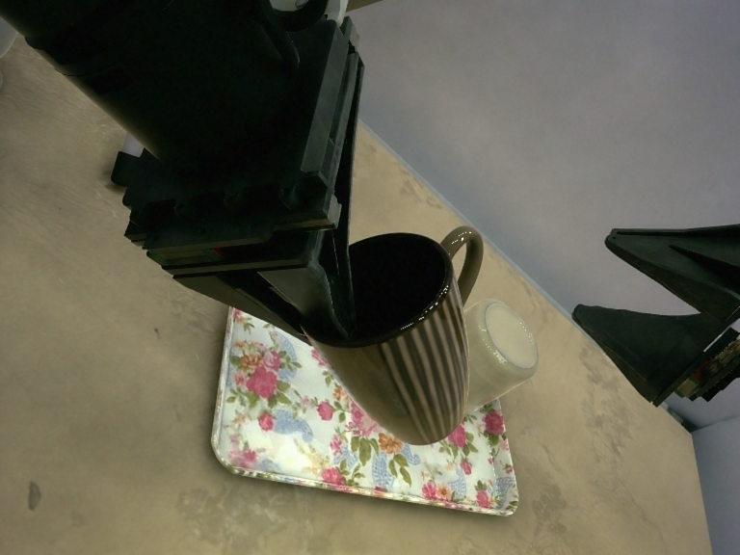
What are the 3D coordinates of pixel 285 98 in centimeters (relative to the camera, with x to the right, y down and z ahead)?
(-2.6, -5.6, 16.4)

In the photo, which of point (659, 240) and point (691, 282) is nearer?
point (691, 282)

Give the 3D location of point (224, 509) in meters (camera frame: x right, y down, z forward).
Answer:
(-0.094, 0.151, 0.340)

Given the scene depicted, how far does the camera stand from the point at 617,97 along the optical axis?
623 mm

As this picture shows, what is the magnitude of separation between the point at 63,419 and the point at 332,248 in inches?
8.81

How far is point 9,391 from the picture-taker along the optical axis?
30.3 cm

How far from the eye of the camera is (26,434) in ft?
0.974

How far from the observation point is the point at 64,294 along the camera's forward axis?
35.2 cm

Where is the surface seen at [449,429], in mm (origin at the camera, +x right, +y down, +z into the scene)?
(37, 70, 241)

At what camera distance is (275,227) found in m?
0.162

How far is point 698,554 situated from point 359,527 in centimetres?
50.8

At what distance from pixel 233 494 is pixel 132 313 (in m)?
0.145

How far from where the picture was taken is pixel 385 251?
0.239 meters

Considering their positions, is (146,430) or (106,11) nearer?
(106,11)

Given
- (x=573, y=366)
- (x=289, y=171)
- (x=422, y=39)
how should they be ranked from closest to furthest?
1. (x=289, y=171)
2. (x=422, y=39)
3. (x=573, y=366)

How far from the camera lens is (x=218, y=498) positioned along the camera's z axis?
1.117 feet

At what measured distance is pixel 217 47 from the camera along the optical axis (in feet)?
0.458

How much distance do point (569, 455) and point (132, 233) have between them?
56.1 centimetres

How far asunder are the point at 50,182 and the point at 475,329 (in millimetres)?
360

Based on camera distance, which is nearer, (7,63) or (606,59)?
(7,63)

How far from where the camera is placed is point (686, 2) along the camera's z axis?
1.807 ft

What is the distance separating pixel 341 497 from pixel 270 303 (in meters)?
0.244

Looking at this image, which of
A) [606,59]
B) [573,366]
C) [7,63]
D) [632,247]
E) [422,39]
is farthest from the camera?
[573,366]
